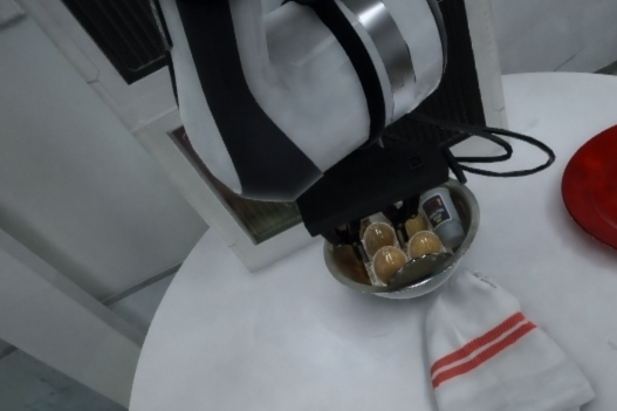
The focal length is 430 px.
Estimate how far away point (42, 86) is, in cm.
74.1
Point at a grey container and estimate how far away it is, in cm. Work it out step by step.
Location: (437, 216)
Edge pixels: (428, 224), (456, 212)
Apparent size = √((456 - 428)² + (224 - 212)²) = 30 px
Actual size ≈ 3.6 cm
Depth = focal length · actual size / apparent size = 430 · 3.6 / 30 = 51.6 cm
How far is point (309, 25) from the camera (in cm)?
24.1
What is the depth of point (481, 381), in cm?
43.3
